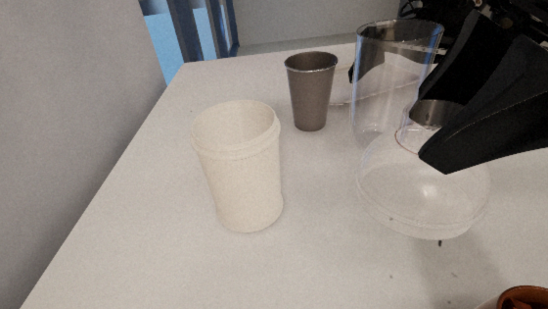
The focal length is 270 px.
Question: Do you think the dark tapered cup located at [314, 101] or the clear round lid located at [459, 200] is closer to the camera?
Answer: the clear round lid

Question: How long would a straight line from the dark tapered cup located at [314, 101] to the off-white cup located at [219, 142] be?
Answer: 0.193 meters

Question: Estimate depth: the off-white cup located at [219, 142].
Answer: 0.355 meters

Question: Please report the distance between the lens and the spot at pixel [316, 117].
Answer: 0.488 meters

Question: At what distance from the camera does the spot at pixel [176, 143] appear?
Answer: 0.516 meters

Question: The spot at pixel [107, 238] or the spot at pixel [309, 148]: which one is farther away from the camera?
Answer: the spot at pixel [309, 148]

Question: Say how far the spot at pixel [44, 150] is from the clear round lid located at [459, 200].
Answer: 0.513 meters

Question: How far into the scene is the spot at pixel [312, 241], counting from the camera?
Answer: 0.332 meters

